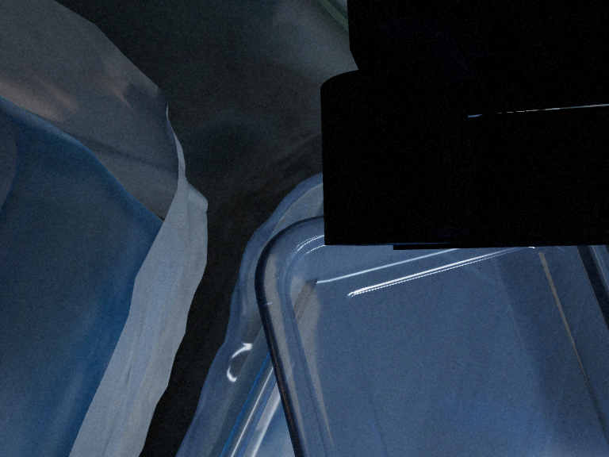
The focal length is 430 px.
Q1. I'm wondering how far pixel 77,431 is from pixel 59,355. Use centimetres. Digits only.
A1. 3.1

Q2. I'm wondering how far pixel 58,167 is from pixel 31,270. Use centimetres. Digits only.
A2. 1.5

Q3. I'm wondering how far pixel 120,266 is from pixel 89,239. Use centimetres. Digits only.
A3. 2.5

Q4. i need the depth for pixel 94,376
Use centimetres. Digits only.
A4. 9.9

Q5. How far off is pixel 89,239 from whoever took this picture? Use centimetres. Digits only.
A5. 7.5

